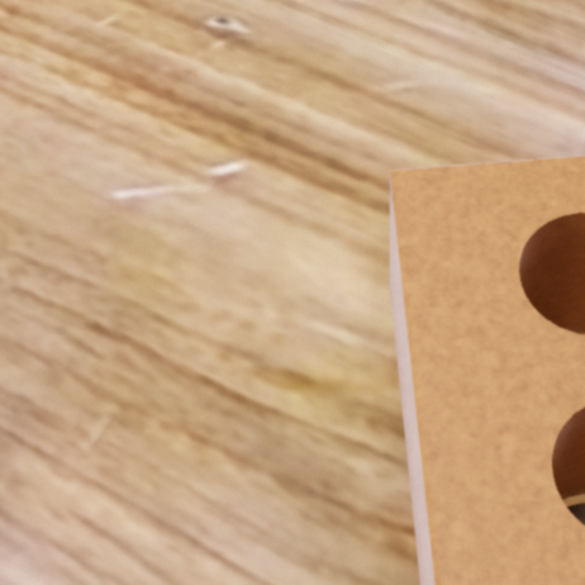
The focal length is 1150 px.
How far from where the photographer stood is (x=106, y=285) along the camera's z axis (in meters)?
0.200

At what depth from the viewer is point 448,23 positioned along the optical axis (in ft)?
0.739

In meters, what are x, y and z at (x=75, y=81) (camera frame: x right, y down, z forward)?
(-0.041, -0.040, 0.224)

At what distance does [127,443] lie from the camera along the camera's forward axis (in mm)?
185

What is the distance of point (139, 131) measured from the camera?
21.7 cm

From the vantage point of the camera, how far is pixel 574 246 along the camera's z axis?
0.167 meters

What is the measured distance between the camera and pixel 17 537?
0.178 metres

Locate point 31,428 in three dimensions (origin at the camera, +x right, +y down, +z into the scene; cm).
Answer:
(-4.2, 2.2, 18.7)

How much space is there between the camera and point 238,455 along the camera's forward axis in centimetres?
18.2

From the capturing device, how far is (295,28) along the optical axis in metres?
0.227

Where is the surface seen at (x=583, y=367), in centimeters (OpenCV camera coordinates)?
(3.8, 1.0, 14.7)

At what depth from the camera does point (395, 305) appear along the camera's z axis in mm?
179

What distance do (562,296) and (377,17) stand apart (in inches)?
3.06
